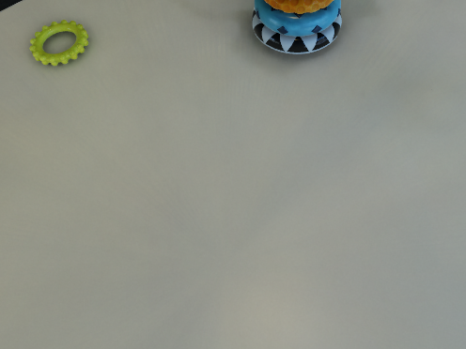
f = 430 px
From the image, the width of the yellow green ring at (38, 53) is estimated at 7 cm.
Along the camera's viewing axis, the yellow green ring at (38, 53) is 51 cm out.
